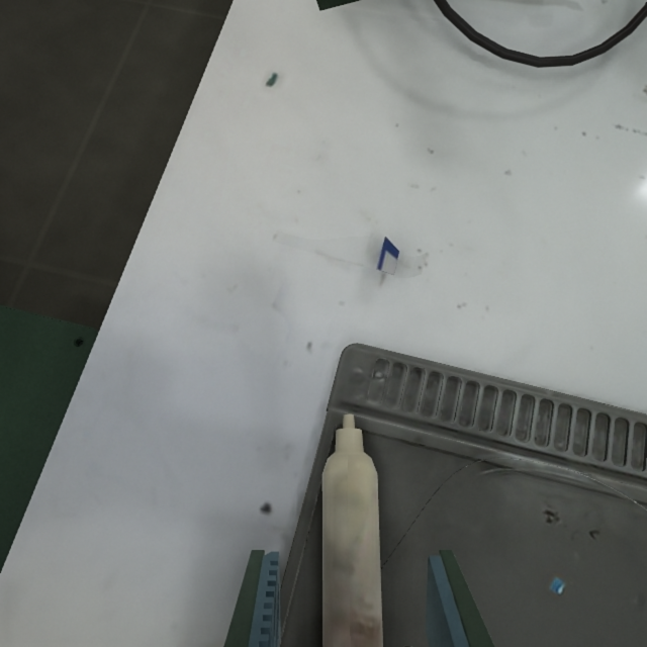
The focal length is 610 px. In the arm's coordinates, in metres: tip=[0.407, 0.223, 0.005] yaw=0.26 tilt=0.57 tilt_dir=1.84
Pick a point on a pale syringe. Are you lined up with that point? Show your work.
Pale syringe: pixel (357, 611)
Where the gripper would land: (349, 588)
Offset right in the image ≈ 0.003 m
Offset up in the image ≈ -0.006 m
Image right, in the arm's axes = (cos(yaw), sin(yaw)) = (cos(0.26), sin(0.26)) = (0.966, 0.257)
Image up, in the arm's axes = (-sin(yaw), cos(yaw)) = (-0.257, 0.966)
Move = offset right × image right + offset up × image up = 0.003 × (0.966, 0.257) + (-0.006) × (-0.257, 0.966) = (0.004, -0.005) m
Goal = tip + move = (0.407, 0.223) + (0.004, -0.005) = (0.411, 0.218) m
Length of the move = √(0.004² + (-0.005)²) = 0.006 m
Lined up (within 0.02 m)? 0.006 < 0.02, so yes
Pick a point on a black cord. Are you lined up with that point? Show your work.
Black cord: pixel (537, 63)
Where the gripper would land: (349, 588)
Offset right in the image ≈ 0.077 m
Offset up in the image ≈ 0.191 m
Image right, in the arm's axes = (cos(yaw), sin(yaw)) = (cos(0.26), sin(0.26)) = (0.966, 0.257)
Image up, in the arm's axes = (-sin(yaw), cos(yaw)) = (-0.257, 0.966)
Move = offset right × image right + offset up × image up = 0.077 × (0.966, 0.257) + 0.191 × (-0.257, 0.966) = (0.025, 0.204) m
Goal = tip + move = (0.407, 0.223) + (0.025, 0.204) = (0.432, 0.427) m
Length of the move = √(0.025² + 0.204²) = 0.206 m
Lined up (within 0.02 m)? 0.206 ≥ 0.02, so no
